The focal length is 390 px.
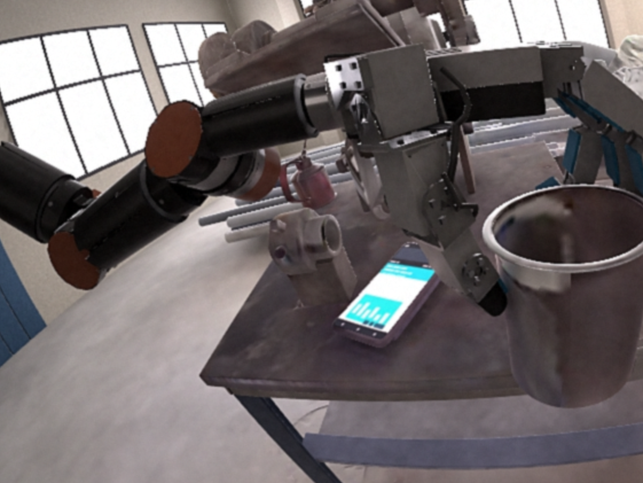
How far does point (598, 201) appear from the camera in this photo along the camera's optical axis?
0.720 ft

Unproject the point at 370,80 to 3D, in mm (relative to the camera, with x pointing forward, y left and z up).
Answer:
(156, -20, 68)

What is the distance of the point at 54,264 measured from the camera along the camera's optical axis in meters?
0.43

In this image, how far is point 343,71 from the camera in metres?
0.17

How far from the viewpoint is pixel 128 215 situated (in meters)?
0.35

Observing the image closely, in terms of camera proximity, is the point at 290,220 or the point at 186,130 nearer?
the point at 186,130

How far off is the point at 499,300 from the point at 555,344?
43 mm

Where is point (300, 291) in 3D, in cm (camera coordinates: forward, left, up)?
(51.0, 2.7, -6.6)

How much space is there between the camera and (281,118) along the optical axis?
24.7 cm

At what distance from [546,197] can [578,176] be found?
1.47 inches

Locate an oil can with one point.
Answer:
(316, 185)

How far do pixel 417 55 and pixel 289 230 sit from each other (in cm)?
31.3

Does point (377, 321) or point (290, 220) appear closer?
point (377, 321)

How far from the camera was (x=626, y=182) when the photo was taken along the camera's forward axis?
205 millimetres

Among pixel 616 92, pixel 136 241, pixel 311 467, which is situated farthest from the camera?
pixel 311 467

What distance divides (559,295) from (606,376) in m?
0.08

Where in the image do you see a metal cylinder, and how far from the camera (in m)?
[582,335], 0.175 m

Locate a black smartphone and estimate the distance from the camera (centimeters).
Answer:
(406, 281), 43.9 centimeters

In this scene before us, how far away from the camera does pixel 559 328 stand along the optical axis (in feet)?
0.59

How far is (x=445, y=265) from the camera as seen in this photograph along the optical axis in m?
0.20
